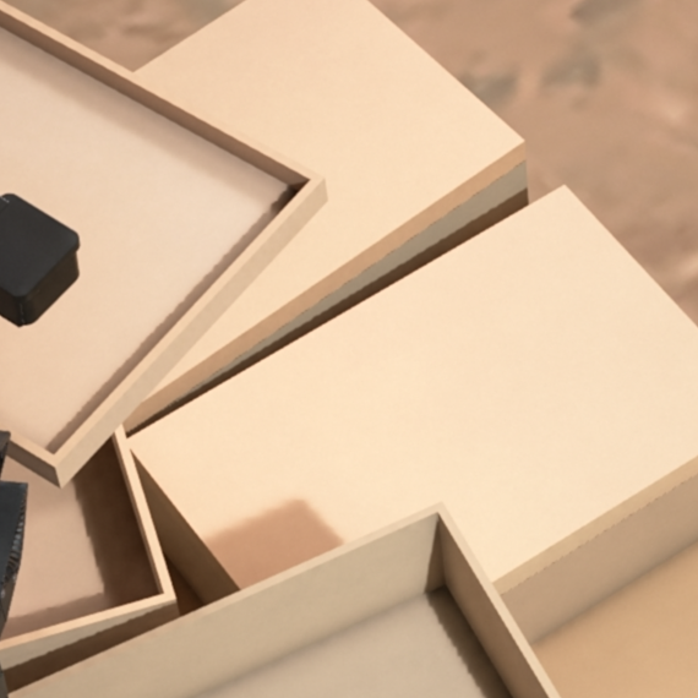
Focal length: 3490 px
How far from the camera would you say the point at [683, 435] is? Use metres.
2.25
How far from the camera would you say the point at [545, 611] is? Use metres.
2.27
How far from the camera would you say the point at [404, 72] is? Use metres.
2.45
